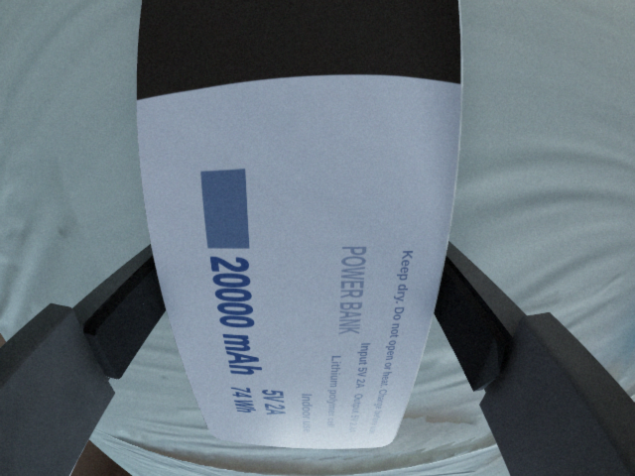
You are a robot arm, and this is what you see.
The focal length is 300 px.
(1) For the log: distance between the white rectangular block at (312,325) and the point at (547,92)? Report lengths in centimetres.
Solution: Approximately 12.4 cm.
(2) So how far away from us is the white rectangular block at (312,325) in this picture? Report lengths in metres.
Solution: Maybe 0.063 m.
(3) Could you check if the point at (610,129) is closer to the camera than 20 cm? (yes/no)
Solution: Yes
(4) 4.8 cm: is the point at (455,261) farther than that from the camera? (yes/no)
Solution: Yes
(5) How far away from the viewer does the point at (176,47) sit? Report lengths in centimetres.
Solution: 4.1 cm or so.
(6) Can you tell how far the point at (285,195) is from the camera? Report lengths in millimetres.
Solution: Maybe 52 mm.
